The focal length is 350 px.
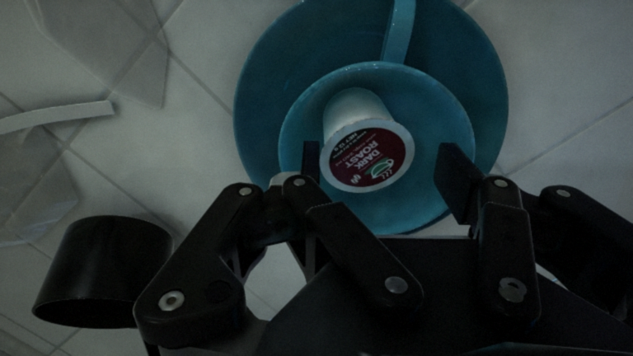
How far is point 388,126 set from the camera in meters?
0.171

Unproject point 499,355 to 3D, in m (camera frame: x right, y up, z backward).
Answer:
(0.022, -0.021, -0.042)

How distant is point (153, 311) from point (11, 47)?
0.815 feet

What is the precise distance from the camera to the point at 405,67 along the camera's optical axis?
158 mm

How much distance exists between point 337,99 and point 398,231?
0.084 meters

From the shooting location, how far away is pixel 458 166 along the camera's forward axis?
14.3cm

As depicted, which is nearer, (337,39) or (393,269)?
(393,269)

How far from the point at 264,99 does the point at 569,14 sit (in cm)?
17.8

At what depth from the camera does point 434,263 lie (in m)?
0.091

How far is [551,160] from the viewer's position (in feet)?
0.776

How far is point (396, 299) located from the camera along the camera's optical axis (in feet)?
0.237

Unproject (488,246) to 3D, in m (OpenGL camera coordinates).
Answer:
(0.043, -0.017, -0.088)

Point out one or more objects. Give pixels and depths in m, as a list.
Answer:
- white utensil (96, 111): 0.234 m
- coffee pod (358, 117): 0.176 m

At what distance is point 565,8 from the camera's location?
19.5 cm

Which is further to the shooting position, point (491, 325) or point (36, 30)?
point (36, 30)

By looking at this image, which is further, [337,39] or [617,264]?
[337,39]

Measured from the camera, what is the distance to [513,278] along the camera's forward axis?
78 mm

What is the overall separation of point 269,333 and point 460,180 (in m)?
0.100
